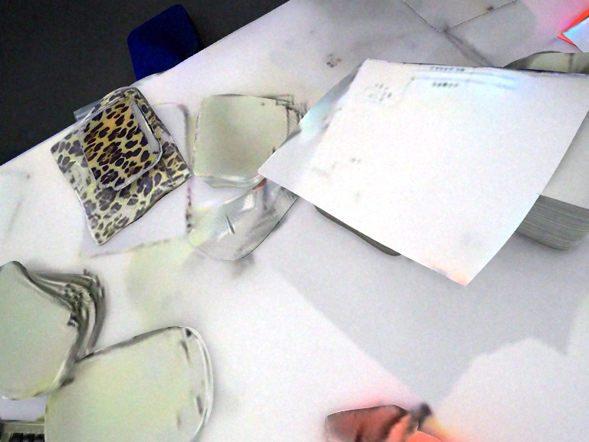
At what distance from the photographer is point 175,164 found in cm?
53.7

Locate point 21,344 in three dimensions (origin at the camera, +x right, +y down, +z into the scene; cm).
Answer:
(-38.1, 17.2, 47.9)

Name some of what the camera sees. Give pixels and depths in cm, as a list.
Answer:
- white paper sheet (396, 131): 32.8 cm
- leopard print rounded square (113, 147): 55.4 cm

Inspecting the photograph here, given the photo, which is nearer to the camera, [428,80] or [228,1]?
[428,80]

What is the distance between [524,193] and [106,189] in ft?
1.873

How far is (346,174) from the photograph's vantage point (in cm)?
33.5

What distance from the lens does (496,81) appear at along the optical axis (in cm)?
30.1

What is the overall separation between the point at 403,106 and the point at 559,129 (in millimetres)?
128

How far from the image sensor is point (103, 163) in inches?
21.61

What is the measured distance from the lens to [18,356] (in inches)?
18.67

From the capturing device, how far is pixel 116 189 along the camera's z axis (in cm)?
52.8

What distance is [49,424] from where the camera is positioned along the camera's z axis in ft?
1.478

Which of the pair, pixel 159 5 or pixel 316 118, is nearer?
pixel 316 118

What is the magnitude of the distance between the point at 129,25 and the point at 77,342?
1912 millimetres

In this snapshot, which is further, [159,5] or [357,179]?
[159,5]

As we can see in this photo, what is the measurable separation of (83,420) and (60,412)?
0.127 feet

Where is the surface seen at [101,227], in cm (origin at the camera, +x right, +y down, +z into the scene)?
(-30.5, 1.0, 54.2)

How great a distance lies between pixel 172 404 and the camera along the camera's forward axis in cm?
41.5
